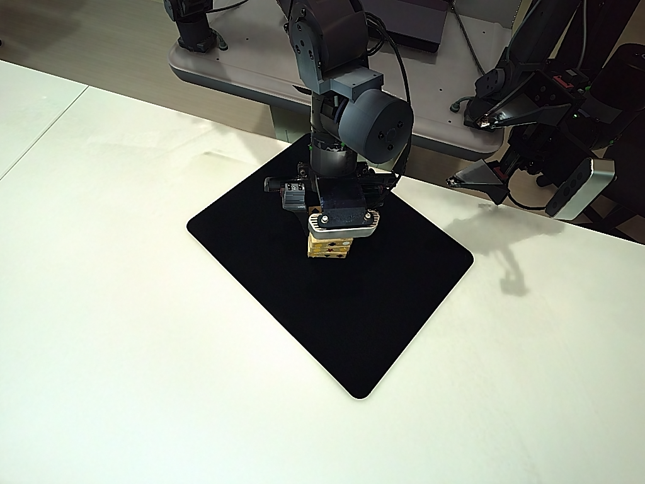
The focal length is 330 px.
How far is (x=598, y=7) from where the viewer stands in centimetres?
38.2

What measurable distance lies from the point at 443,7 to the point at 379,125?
0.701m

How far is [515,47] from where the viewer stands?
516 millimetres

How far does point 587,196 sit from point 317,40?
0.305 meters

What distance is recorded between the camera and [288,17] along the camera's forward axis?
0.325m

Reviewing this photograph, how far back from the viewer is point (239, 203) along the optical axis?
0.535 m

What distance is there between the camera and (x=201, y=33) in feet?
2.178

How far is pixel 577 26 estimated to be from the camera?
0.410m

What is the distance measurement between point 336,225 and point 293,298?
0.535ft

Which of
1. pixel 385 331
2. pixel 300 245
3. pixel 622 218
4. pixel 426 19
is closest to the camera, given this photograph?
pixel 385 331

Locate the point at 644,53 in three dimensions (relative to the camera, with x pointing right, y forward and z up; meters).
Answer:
(0.339, 0.350, 0.198)

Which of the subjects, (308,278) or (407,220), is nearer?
(308,278)

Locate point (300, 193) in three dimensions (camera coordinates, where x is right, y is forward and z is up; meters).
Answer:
(-0.027, 0.405, 0.059)

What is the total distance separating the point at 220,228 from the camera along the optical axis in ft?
1.678

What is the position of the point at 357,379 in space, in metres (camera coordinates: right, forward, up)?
(0.045, 0.426, -0.176)

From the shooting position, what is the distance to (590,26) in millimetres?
393

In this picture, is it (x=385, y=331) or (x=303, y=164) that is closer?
(x=303, y=164)

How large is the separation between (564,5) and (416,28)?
0.324 meters

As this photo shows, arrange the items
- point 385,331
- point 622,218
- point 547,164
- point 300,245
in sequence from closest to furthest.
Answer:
point 547,164, point 385,331, point 300,245, point 622,218

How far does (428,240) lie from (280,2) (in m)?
0.370

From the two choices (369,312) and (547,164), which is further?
(369,312)

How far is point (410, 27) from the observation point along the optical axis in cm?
70.9

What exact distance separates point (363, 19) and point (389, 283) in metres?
0.330
